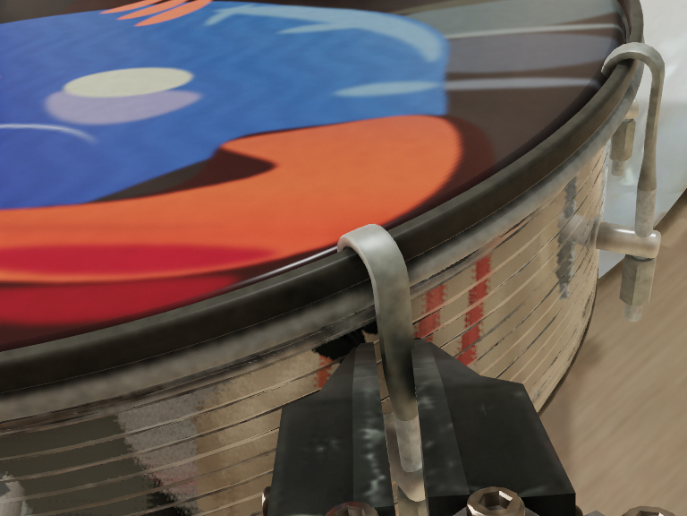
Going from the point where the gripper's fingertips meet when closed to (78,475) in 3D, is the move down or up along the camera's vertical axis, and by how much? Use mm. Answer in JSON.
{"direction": "down", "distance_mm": 20}

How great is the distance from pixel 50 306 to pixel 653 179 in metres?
0.14

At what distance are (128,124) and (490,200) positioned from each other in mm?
92

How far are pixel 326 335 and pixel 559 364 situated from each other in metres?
0.09

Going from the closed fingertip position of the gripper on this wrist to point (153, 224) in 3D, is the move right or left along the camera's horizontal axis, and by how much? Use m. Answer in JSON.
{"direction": "left", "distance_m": 0.044}

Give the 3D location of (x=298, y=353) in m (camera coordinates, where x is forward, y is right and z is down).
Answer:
(0.129, -0.008, 0.017)

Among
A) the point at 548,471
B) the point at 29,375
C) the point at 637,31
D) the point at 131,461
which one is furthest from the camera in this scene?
the point at 637,31

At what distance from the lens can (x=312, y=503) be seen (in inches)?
3.10

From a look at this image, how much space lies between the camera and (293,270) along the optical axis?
0.12 metres

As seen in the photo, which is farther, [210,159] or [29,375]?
[210,159]

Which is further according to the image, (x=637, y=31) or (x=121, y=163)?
(x=637, y=31)

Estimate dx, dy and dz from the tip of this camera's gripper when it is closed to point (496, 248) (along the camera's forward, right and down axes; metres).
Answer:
(0.008, 0.022, -0.020)

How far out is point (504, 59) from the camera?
7.12 inches

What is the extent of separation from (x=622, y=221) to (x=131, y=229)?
0.809 feet

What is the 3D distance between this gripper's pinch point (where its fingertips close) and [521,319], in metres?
0.04

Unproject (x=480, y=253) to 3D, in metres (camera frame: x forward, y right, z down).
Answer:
(0.144, 0.027, -0.001)

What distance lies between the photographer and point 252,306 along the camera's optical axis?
0.11 metres

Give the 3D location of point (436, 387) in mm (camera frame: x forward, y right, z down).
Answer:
(101, 13, 18)

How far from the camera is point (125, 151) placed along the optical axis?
0.16 m

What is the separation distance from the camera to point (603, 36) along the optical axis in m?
0.19

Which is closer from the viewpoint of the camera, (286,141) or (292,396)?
(292,396)

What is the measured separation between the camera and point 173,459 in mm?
132

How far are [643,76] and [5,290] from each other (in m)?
0.34

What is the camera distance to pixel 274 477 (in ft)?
0.28

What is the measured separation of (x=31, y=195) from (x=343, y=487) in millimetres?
103

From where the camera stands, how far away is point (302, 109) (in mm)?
171

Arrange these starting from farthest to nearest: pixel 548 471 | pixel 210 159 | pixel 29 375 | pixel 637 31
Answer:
pixel 637 31 → pixel 210 159 → pixel 29 375 → pixel 548 471
